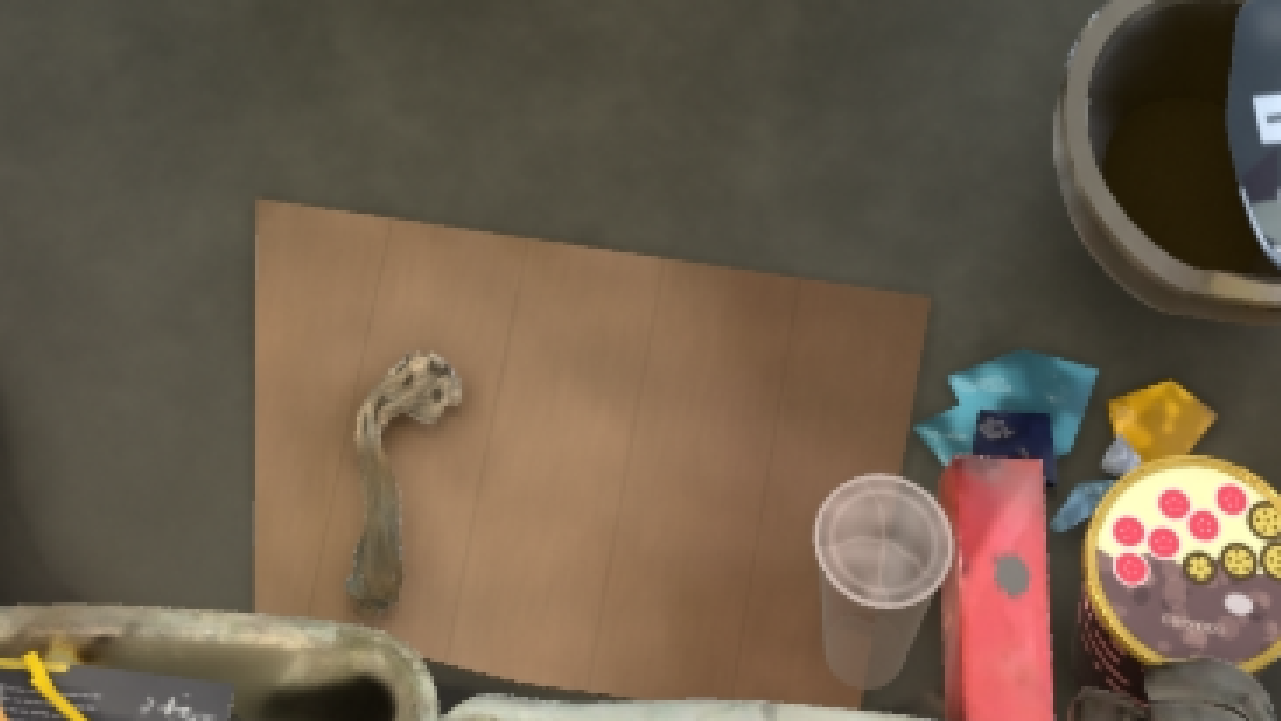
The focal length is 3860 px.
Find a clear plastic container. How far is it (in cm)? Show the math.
Pixel: (859, 547)
Edges: (822, 581), (940, 581)
Size in the image = 940 - 822 = 118 px
True size ≈ 8.3 cm
Distance from the camera = focal length · true size / size in the image = 3860 · 8.3 / 118 = 271.5 cm
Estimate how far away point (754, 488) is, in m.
2.90
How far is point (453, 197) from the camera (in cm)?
298.3
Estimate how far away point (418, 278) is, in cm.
294.6
